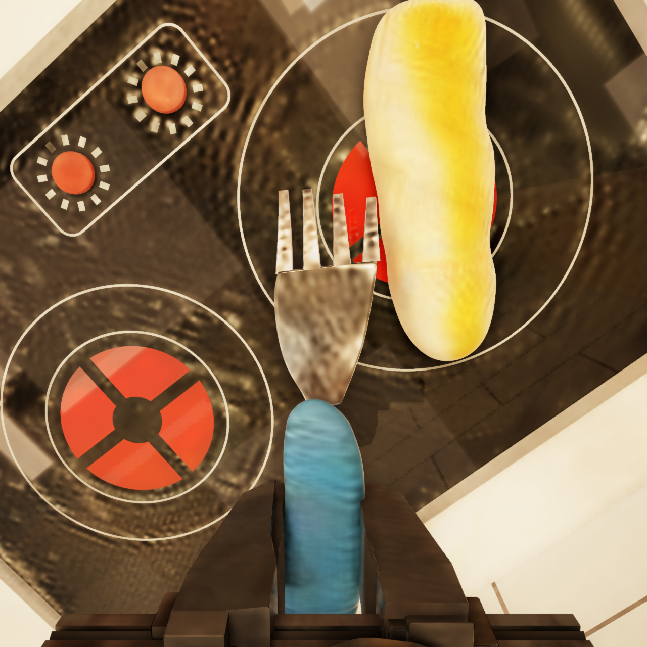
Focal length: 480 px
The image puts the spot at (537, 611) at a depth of sixteen centimetres.
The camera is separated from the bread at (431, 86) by twelve centimetres.
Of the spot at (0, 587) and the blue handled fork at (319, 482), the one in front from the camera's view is the blue handled fork at (319, 482).
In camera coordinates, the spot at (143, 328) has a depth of sixteen centimetres.
